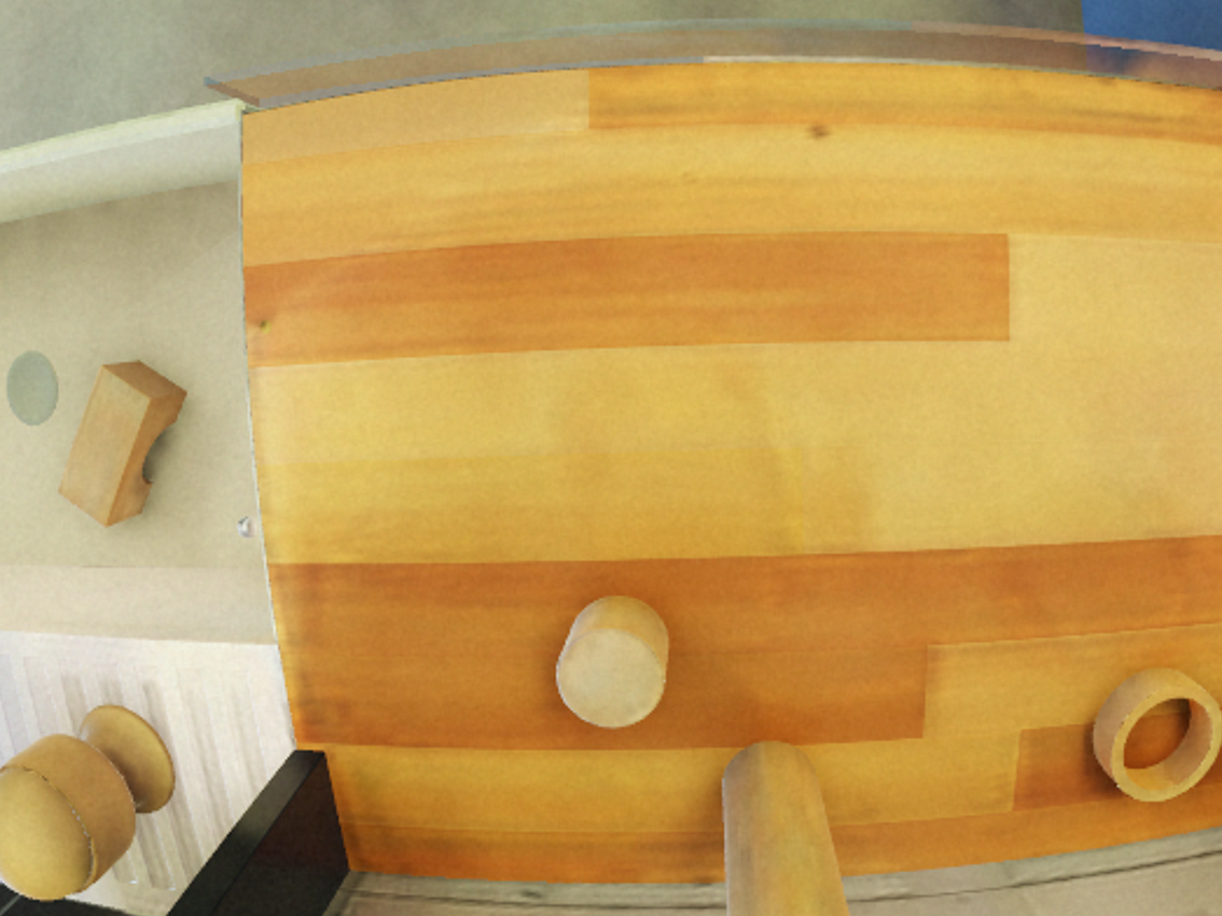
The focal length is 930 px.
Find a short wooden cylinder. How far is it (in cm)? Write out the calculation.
Location: (634, 639)
Endpoints: (558, 661), (665, 661)
Size in the image = 665 - 558 = 107 px
True size: about 2.8 cm
Depth = focal length * true size / size in the image = 930 * 2.8 / 107 = 24.3 cm
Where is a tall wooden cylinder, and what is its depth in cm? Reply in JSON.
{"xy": [793, 847], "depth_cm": 21.3}
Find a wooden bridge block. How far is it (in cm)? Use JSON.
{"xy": [108, 482], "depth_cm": 32.1}
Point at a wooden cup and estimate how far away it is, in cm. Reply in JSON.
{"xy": [127, 776], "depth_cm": 25.7}
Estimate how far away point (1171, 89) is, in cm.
24.1
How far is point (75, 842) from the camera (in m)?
0.214
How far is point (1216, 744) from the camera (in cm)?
25.8
